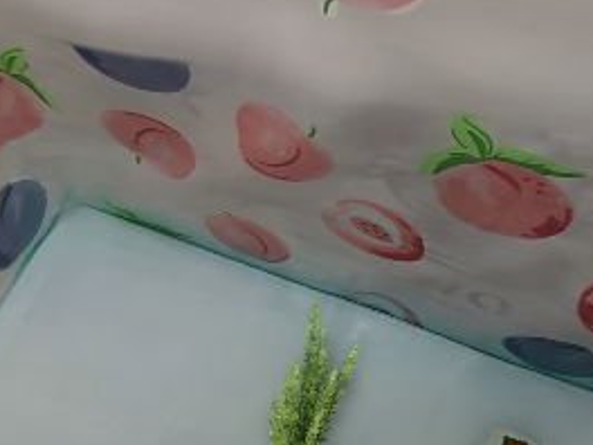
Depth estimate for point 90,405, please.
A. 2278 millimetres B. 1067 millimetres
B.
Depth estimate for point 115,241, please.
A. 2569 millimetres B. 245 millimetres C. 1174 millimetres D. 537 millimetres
C.
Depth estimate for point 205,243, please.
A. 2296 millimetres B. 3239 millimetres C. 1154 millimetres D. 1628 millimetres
C.
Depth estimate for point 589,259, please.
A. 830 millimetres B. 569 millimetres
A.
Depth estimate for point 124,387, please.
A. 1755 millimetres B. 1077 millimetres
B.
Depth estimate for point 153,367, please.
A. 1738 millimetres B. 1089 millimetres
B.
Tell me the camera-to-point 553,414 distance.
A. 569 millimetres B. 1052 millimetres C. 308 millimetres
B.
